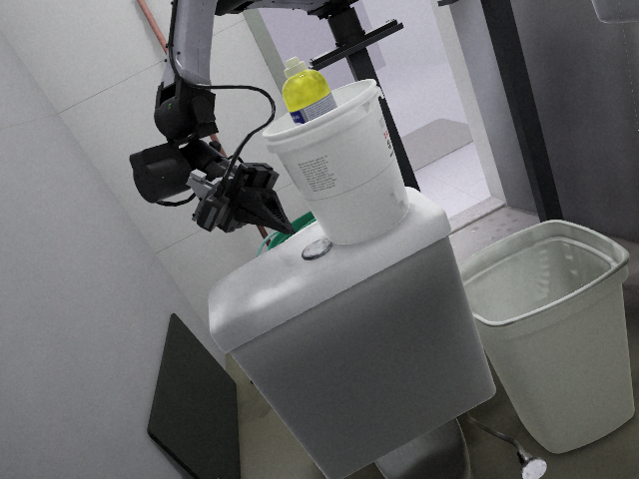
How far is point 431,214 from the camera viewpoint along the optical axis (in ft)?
1.98

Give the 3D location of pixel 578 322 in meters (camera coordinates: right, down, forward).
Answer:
(0.488, 0.157, 0.858)

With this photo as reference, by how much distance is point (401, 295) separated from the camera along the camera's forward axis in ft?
2.10

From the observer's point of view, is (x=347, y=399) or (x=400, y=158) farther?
(x=400, y=158)

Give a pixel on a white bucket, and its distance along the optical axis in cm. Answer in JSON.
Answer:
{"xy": [359, 206], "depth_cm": 58.4}

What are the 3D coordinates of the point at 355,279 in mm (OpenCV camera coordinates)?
(48, 54, 606)

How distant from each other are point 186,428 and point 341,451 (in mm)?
692

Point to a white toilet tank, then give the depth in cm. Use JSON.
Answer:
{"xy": [368, 319], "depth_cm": 64.2}

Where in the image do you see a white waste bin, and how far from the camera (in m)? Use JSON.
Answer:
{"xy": [580, 387], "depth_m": 0.937}

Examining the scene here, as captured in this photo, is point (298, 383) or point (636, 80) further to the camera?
point (636, 80)

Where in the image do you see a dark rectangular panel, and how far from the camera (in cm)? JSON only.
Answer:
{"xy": [199, 413], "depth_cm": 137.6}

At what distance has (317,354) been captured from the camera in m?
0.64

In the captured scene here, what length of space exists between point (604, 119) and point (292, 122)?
3.786 feet

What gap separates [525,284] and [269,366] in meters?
0.72

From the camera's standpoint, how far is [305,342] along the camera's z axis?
63.2cm

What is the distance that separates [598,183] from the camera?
151.6 centimetres

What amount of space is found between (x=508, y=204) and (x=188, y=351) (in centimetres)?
147.7

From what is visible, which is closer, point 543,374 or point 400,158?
point 543,374

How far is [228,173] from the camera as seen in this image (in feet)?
1.86

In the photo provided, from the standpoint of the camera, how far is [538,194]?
3.843ft

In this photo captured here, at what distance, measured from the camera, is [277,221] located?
0.62 metres
